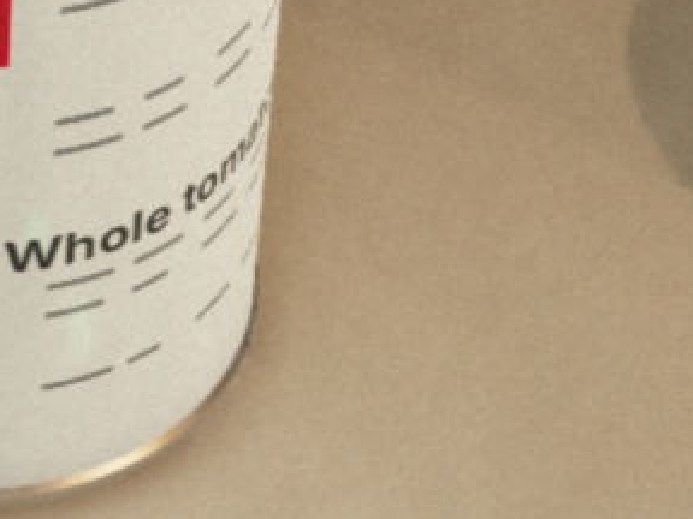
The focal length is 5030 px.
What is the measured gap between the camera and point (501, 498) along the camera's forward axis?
62.3 cm

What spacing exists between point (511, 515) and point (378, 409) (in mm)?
23

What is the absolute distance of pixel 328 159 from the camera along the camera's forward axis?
2.172 feet

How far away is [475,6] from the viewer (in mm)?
685

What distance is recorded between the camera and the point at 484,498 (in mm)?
623

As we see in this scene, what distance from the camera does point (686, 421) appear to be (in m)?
0.635

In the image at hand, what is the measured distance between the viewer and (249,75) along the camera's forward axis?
59.1 cm

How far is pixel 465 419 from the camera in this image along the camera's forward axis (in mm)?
632

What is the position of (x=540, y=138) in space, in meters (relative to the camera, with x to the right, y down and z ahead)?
(0.026, -0.016, 0.668)

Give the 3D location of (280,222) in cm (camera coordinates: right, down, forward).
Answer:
(-0.9, -0.5, 65.3)

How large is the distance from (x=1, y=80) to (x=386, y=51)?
4.83 inches

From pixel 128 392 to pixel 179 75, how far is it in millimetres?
51

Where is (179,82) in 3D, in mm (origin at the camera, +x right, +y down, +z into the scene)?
(-19, -20, 576)

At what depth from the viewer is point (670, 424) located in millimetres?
634

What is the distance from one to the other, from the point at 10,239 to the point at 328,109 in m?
0.096

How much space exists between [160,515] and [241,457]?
1.4 cm

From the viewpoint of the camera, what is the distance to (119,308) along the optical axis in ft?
1.961
